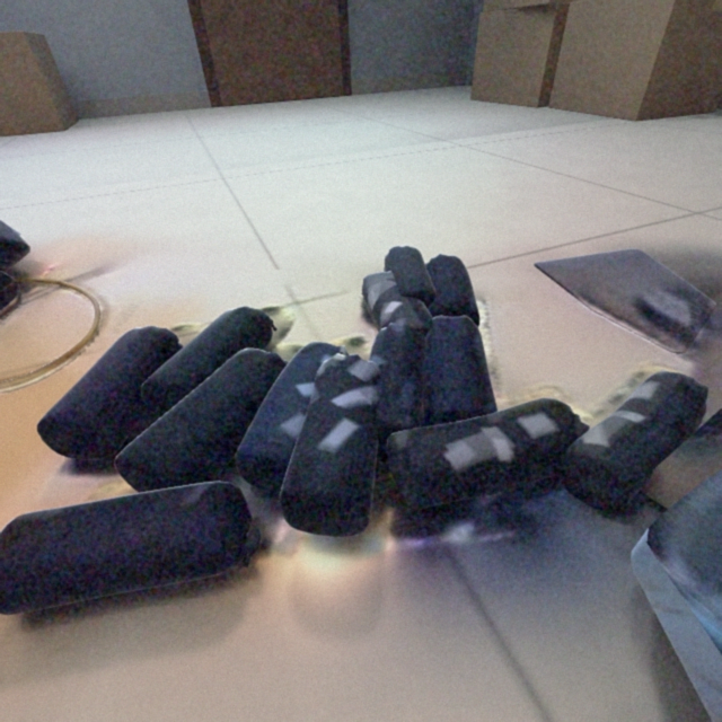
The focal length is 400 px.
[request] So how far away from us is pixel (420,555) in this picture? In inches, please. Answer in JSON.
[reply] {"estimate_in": 11}
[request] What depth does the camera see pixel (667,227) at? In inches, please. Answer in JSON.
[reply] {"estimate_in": 29}
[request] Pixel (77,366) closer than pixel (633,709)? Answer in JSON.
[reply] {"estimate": false}
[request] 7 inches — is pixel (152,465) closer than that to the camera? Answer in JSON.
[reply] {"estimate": false}
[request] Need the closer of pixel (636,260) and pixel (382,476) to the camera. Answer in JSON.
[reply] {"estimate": "pixel (382,476)"}
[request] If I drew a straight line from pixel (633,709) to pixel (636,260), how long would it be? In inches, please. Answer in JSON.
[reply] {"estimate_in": 23}
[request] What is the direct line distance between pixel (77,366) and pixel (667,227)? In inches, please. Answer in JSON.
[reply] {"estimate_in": 38}
